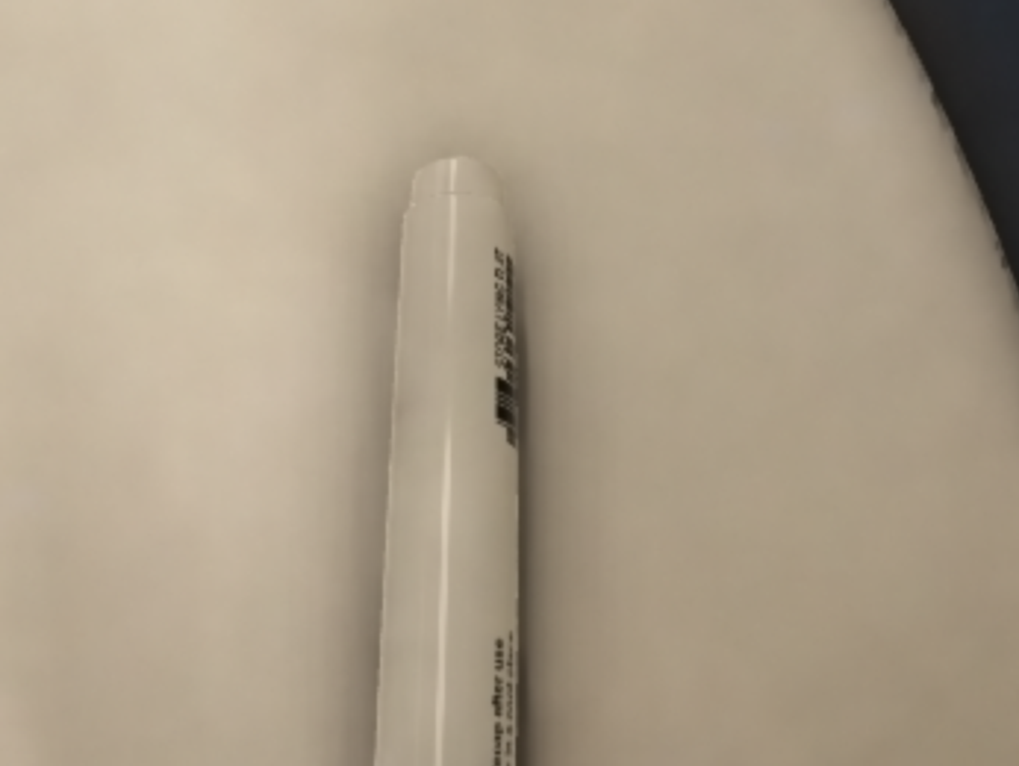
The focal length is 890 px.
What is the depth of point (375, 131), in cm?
13.5
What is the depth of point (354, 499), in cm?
11.0
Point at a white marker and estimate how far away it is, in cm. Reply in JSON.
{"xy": [440, 611], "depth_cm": 8.8}
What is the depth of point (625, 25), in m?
0.15
